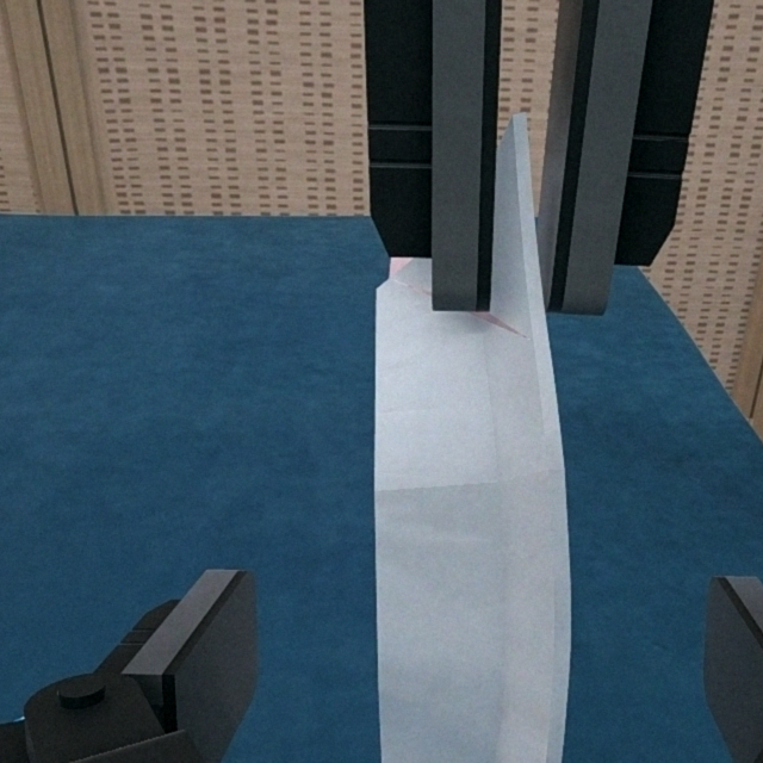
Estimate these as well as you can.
Prompt: Checking: how far is the surface at <147, 478> from my camera right now? Give it in centimetres. Answer in a sentence.
Response: The surface at <147, 478> has a depth from the camera of 47.9 cm.

Prompt: Where does the surface at <147, 478> sit, left or right, with respect to the gripper? Answer in a sentence.
Response: To reach the surface at <147, 478>, the hand has to go left.

